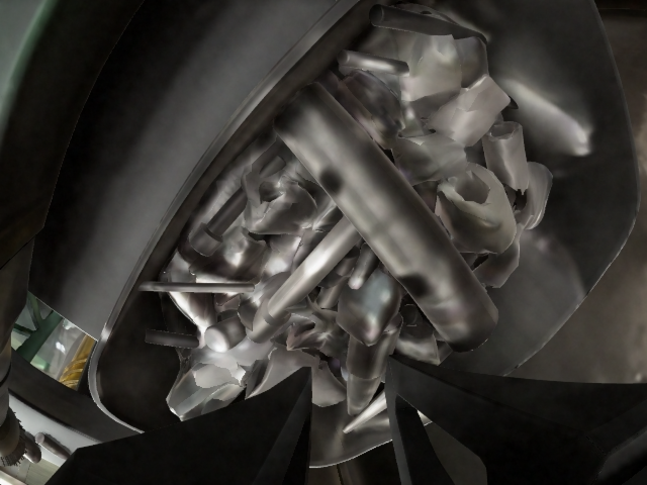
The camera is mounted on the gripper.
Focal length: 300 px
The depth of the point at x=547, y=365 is 15.4 cm.
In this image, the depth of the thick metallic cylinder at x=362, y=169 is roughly 6.2 cm.
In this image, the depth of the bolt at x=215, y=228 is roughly 8.2 cm.
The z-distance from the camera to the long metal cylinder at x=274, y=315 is 8.2 cm.
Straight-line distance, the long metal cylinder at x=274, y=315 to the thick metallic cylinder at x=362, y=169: 4.7 cm.
